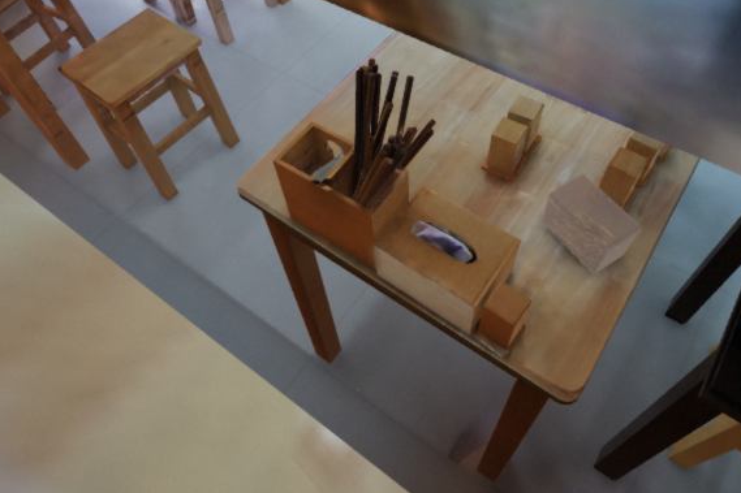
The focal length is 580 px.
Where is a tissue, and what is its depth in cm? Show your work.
Pixel: (426, 229)
Opposite edges: (413, 225), (471, 257)
Apparent size = sqrt((471 - 413)**2 + (257 - 225)**2) = 66 px
Physical size ~ 8.8 cm
Depth = focal length * physical size / apparent size = 580 * 8.8 / 66 = 77.3 cm
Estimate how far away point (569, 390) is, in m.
0.725
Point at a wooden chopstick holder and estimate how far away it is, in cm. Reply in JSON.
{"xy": [361, 229], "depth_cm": 77.2}
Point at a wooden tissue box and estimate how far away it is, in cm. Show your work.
Pixel: (418, 269)
Opposite edges: (415, 299), (472, 213)
Apparent size = sqrt((472 - 415)**2 + (299 - 213)**2) = 103 px
Physical size ~ 14.3 cm
Depth = focal length * physical size / apparent size = 580 * 14.3 / 103 = 80.5 cm
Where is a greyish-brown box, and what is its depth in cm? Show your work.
Pixel: (580, 203)
Opposite edges: (556, 189), (622, 255)
Apparent size = sqrt((622 - 556)**2 + (255 - 189)**2) = 93 px
Physical size ~ 13.1 cm
Depth = focal length * physical size / apparent size = 580 * 13.1 / 93 = 81.7 cm
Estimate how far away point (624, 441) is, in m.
1.137
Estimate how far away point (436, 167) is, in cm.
94.9
